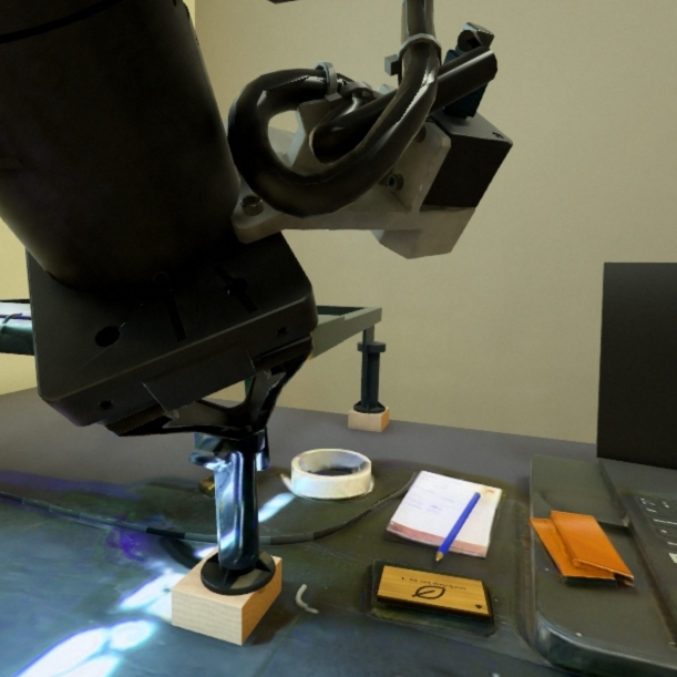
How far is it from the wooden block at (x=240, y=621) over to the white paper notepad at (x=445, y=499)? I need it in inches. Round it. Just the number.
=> 10
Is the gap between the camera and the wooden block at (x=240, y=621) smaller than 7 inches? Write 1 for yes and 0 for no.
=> 0
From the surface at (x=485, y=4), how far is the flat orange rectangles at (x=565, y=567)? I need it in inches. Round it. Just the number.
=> 48
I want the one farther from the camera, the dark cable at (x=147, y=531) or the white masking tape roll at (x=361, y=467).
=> white masking tape roll
